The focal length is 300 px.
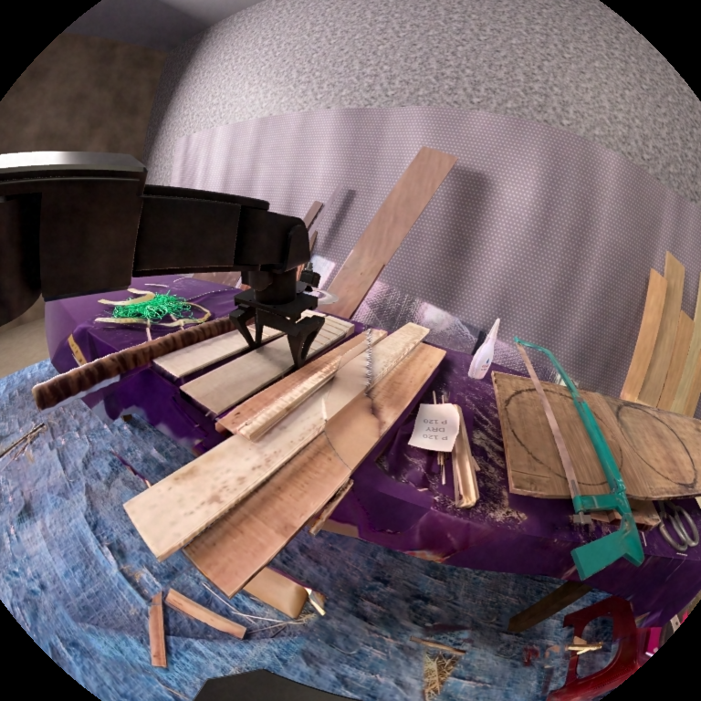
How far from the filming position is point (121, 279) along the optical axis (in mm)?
174

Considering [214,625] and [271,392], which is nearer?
[271,392]

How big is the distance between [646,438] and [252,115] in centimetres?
196.1

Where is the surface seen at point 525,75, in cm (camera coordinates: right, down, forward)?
(67.0, -105.5, 63.6)

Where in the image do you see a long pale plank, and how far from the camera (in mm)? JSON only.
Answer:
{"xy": [190, 514], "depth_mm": 175}

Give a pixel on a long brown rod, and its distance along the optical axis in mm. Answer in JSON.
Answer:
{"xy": [96, 377], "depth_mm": 267}

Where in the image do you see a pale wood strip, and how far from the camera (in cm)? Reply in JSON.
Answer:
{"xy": [465, 500], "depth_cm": 25.1}

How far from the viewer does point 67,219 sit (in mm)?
112

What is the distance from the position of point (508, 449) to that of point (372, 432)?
15.6cm

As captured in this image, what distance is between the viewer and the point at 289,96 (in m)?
1.08

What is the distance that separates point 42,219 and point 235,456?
9.55 inches

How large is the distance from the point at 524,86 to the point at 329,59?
35.26 inches

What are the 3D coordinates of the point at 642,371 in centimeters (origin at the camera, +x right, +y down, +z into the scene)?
(99.3, 7.3, 65.8)

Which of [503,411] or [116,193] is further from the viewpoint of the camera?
[503,411]

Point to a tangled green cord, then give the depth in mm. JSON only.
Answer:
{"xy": [164, 298], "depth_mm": 581}

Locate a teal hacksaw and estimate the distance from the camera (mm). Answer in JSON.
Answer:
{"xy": [590, 557], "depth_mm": 146}

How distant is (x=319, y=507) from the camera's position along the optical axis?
8.77 inches

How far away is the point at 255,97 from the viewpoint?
1150mm

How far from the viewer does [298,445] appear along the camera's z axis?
273mm

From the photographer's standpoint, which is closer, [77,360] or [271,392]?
[271,392]

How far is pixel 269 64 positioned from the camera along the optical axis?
104.3 cm

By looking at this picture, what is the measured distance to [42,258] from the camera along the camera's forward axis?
111mm

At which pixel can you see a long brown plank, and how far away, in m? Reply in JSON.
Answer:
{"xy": [258, 517], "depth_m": 0.199}
